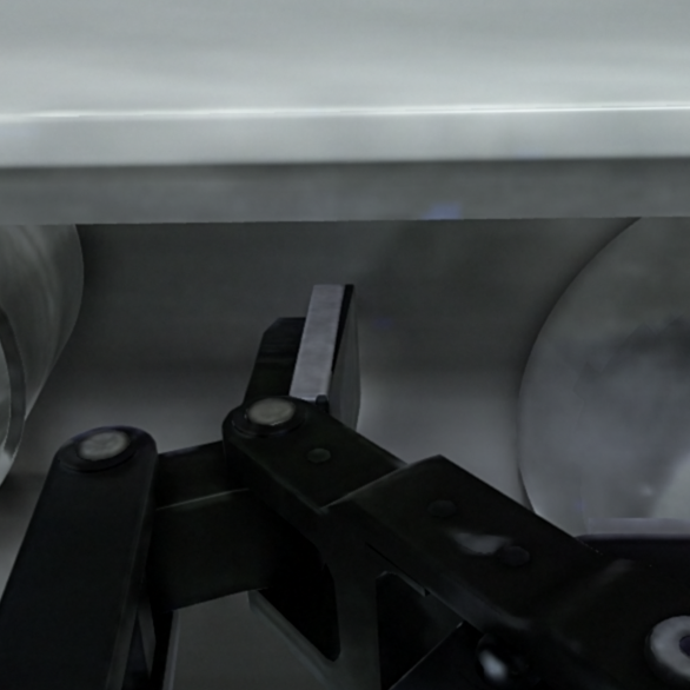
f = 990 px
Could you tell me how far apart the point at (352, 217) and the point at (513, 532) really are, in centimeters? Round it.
Approx. 5 centimetres.
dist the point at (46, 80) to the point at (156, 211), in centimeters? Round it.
Approx. 2 centimetres.
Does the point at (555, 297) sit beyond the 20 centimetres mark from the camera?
Yep.
